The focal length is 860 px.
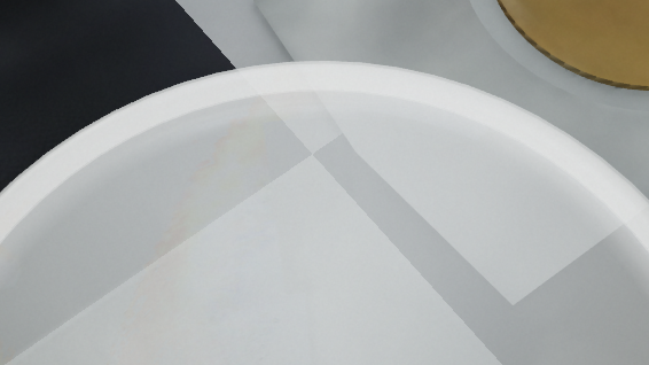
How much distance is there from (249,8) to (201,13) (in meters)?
0.013

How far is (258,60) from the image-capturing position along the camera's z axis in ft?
0.710

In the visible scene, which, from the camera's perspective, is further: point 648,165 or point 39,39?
point 39,39

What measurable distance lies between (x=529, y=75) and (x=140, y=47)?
9.8 cm

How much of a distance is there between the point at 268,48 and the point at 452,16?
0.156 ft

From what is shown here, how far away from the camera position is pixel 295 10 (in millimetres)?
220

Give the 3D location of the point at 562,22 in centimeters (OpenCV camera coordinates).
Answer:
(6.0, -4.0, 21.6)

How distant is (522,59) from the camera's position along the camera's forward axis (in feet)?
0.699

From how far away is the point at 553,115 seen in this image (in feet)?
0.675

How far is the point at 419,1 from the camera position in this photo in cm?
22.1

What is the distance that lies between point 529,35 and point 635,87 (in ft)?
0.095

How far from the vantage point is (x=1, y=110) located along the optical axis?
0.690ft

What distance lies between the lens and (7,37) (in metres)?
0.220

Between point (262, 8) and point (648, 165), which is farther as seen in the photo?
point (262, 8)

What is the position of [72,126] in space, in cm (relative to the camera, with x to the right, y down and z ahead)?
(-6.1, -1.3, 20.8)

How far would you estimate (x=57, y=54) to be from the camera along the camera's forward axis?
218mm

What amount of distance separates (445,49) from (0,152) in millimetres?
111

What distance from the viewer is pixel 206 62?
21.6cm

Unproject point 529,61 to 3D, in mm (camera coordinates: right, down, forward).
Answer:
(51, -30, 213)

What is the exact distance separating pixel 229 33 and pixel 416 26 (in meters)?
0.048
